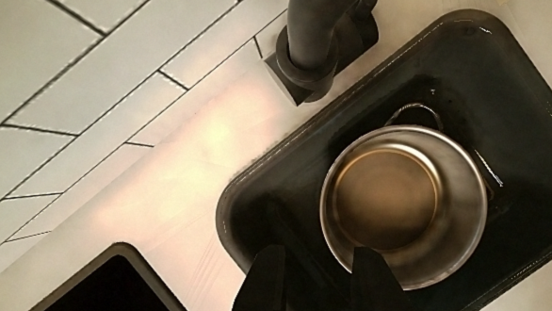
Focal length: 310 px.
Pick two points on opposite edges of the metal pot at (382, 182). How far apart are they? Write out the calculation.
Real span ≈ 12.2 cm
Opposite edges: (335, 258), (471, 156)
Span in pixels = √((471 − 335)² + (258 − 156)²) = 170 px
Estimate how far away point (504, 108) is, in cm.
23.0
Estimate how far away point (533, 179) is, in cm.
24.9
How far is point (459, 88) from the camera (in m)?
0.250
